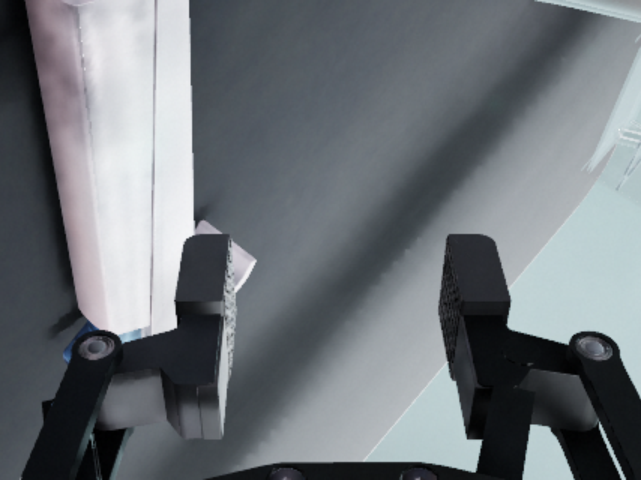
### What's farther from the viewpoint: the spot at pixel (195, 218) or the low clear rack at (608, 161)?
The low clear rack at (608, 161).

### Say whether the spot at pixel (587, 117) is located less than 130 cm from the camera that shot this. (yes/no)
Yes.

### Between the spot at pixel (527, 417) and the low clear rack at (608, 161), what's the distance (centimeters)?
66.2 cm.

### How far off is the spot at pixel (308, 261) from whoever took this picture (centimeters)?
35.5 cm.

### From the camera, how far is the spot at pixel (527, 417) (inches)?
4.7 in.

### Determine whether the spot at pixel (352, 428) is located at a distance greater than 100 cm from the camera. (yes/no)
No.

